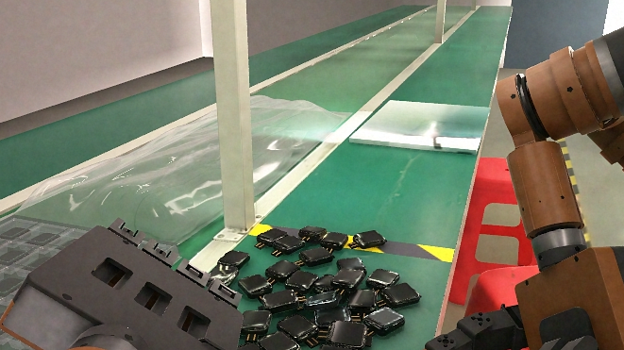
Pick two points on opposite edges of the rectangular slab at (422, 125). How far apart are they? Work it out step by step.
True span ~ 28.2 cm
Endpoints: (368, 120), (483, 131)
Span in pixels = sqrt((483 - 368)**2 + (131 - 120)**2) = 116 px
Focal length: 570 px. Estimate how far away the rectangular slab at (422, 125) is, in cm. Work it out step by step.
Distance from the camera = focal length * true span / span in pixels = 570 * 28.2 / 116 = 138.6 cm
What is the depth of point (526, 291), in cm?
54.9
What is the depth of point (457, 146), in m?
1.232
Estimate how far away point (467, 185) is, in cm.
105.0
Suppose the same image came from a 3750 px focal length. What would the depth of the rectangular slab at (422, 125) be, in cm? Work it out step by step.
Distance from the camera = focal length * true span / span in pixels = 3750 * 28.2 / 116 = 911.6 cm
